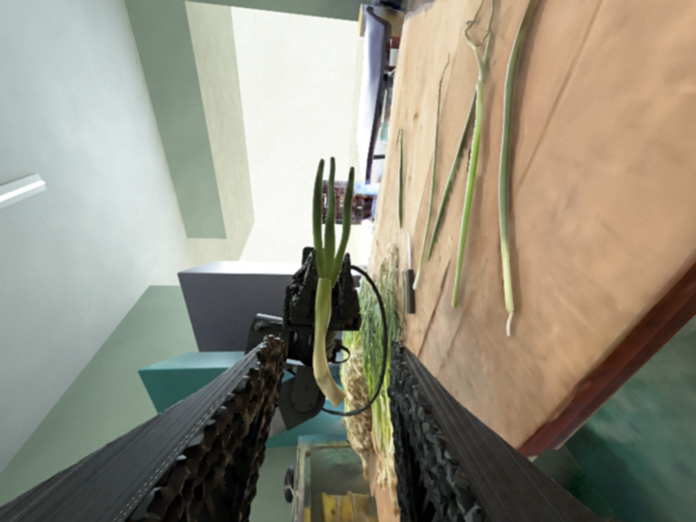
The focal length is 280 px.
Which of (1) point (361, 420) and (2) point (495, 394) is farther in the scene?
(1) point (361, 420)

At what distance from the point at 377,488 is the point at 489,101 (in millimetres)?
1039

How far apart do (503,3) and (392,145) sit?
45.3 centimetres

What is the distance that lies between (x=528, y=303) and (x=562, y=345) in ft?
0.165

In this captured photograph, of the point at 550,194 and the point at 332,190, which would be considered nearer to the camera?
the point at 550,194

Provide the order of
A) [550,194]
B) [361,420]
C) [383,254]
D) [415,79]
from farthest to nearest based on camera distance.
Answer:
[361,420]
[383,254]
[415,79]
[550,194]

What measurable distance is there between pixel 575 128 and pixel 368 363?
674 millimetres

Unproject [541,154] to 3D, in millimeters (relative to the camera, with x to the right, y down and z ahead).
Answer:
(180, -99, 262)

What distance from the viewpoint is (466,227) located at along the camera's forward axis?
1.179 ft

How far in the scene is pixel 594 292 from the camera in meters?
0.209

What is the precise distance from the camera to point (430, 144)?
19.89 inches

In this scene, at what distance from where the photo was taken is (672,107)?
0.539ft

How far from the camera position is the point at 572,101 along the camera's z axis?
23.2cm

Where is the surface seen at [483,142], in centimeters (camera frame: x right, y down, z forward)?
(16.8, -14.7, 34.9)

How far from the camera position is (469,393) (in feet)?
1.209

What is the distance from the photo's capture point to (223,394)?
5.9 cm

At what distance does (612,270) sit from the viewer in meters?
0.197
